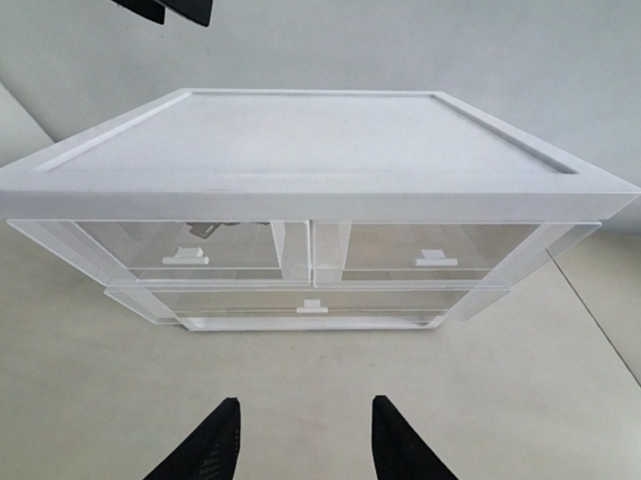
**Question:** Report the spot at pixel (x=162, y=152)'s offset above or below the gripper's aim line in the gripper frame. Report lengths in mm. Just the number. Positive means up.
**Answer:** 125

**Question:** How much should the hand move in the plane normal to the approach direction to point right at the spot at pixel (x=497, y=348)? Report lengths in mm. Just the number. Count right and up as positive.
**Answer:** (249, -84)

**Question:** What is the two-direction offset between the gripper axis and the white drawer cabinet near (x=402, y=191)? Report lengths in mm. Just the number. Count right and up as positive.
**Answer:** (47, 90)

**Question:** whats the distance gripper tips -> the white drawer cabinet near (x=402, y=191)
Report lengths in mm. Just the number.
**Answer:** 107

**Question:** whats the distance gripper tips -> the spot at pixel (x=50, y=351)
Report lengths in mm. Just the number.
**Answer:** 404

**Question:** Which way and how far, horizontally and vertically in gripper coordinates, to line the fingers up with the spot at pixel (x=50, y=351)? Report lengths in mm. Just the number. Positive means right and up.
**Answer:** (-349, -84)

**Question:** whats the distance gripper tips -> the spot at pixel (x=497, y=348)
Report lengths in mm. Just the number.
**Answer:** 327

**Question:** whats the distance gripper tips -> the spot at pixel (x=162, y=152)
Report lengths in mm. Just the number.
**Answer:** 176

